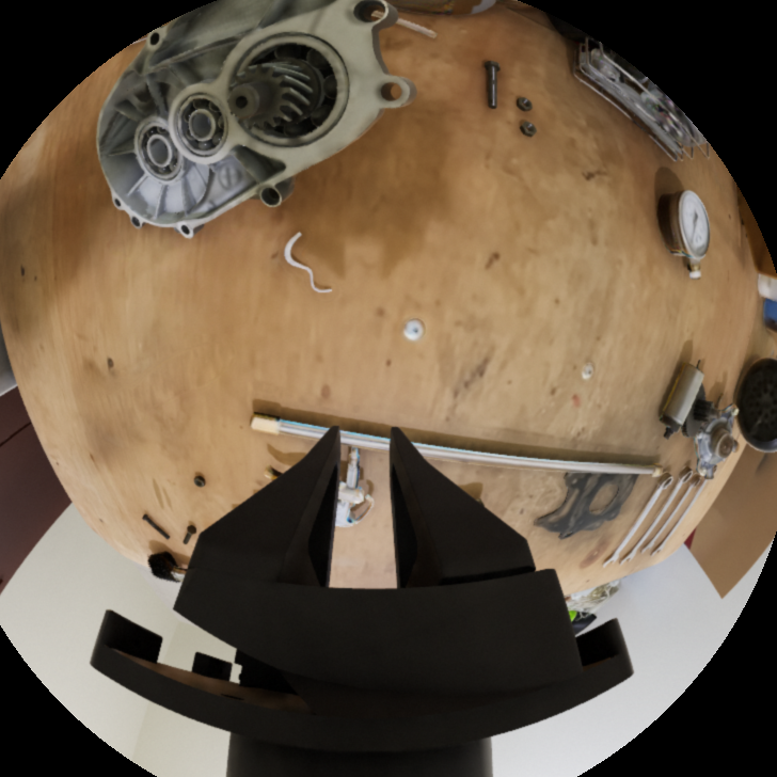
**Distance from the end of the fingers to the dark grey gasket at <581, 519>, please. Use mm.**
295

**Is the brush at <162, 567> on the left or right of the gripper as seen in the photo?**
left

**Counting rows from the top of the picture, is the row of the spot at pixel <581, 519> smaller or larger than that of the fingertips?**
larger

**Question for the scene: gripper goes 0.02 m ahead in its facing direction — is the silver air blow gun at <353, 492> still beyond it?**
yep

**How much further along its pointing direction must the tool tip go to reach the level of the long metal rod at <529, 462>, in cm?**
5.0

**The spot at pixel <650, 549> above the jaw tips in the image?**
nope

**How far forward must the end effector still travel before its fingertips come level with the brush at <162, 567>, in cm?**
0.9

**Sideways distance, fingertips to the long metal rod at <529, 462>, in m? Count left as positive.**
-0.128

